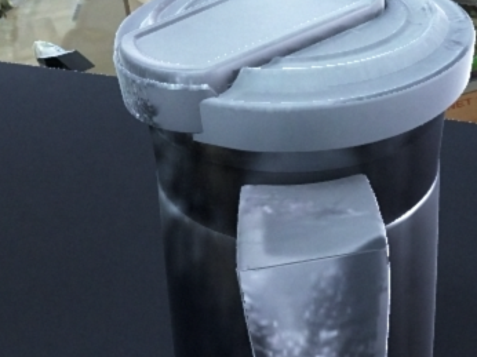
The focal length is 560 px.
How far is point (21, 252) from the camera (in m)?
0.397
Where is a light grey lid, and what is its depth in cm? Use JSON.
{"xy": [175, 58], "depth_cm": 11.0}
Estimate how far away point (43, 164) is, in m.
0.487
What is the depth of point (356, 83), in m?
0.108
